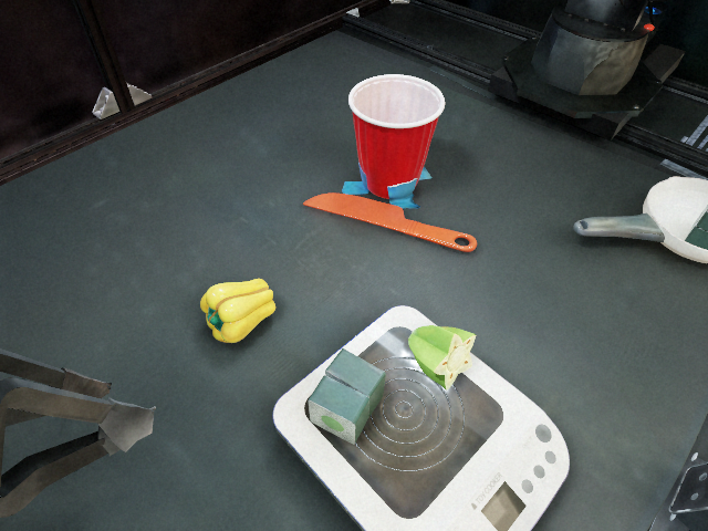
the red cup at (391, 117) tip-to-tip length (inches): 4.7
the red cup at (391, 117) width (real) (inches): 3.3
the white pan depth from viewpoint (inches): 21.6
